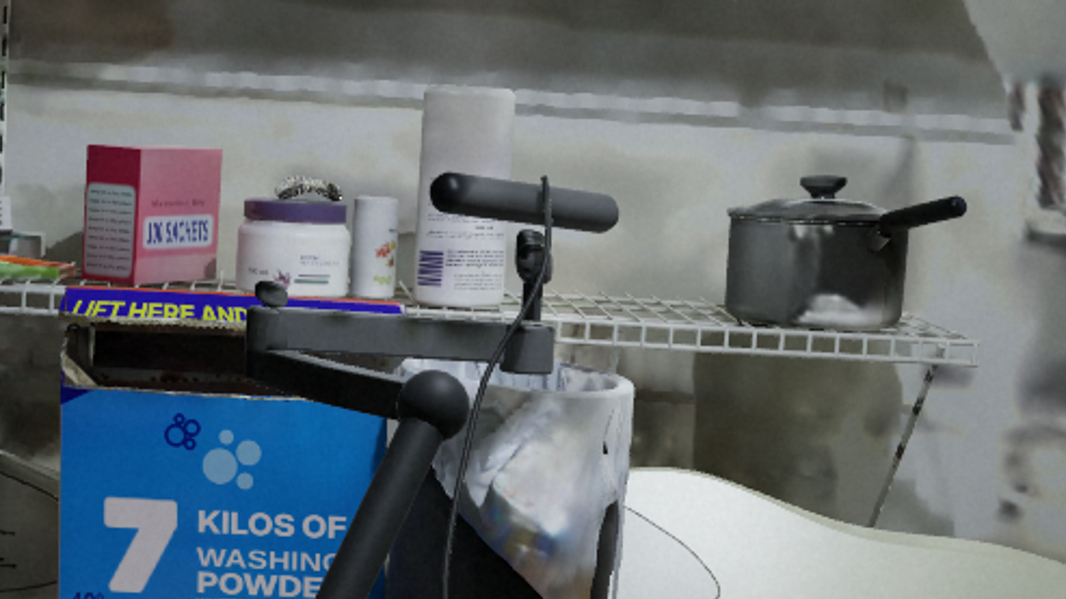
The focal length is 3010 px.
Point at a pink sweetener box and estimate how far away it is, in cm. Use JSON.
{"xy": [132, 208], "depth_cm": 280.4}
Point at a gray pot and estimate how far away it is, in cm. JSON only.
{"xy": [846, 267], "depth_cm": 277.4}
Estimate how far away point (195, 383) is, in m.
2.686
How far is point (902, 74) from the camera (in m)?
3.091
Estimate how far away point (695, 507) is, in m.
2.765
